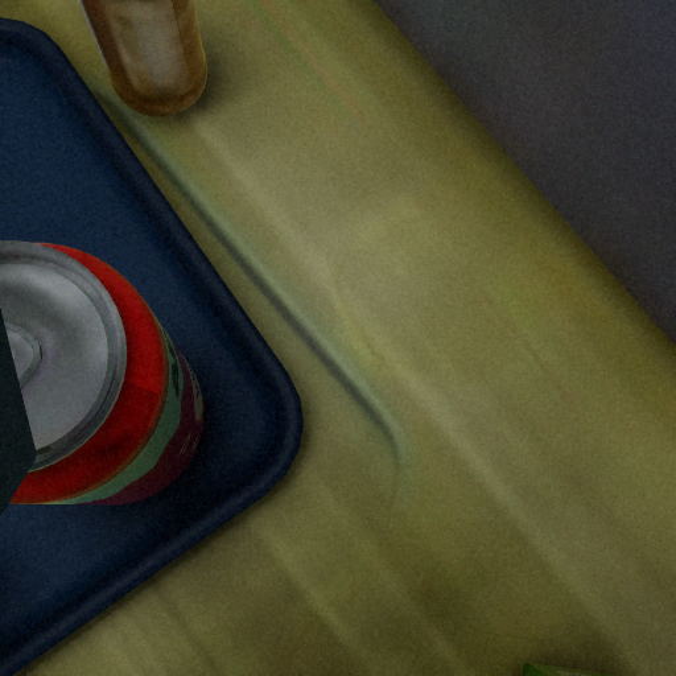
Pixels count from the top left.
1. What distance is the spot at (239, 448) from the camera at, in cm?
About 26.3 cm
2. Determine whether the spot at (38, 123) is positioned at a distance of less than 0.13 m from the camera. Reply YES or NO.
NO
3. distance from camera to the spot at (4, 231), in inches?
About 10.9 in
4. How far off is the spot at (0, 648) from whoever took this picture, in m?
About 0.241 m
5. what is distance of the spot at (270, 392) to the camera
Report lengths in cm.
About 26.3 cm
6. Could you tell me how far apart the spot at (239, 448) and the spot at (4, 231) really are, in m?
About 0.121 m
